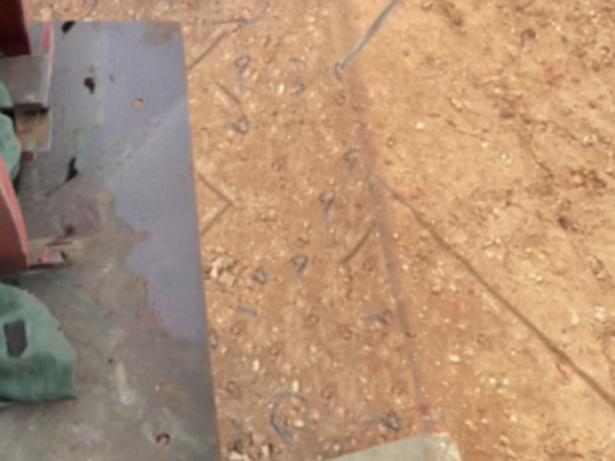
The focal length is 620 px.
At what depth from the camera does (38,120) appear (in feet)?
3.334

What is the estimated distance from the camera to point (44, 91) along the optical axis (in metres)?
1.017

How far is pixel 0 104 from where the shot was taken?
984 mm

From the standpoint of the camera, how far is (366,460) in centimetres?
186.0

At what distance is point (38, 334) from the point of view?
0.930 metres

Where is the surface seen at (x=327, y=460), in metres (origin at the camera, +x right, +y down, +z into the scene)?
(0.032, 0.614, 1.831)

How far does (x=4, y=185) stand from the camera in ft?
2.385

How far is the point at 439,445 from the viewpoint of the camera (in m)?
1.937

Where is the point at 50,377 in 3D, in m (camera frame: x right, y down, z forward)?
(-0.400, 0.228, 0.936)

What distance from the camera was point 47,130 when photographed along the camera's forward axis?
1015mm

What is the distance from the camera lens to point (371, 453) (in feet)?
6.138
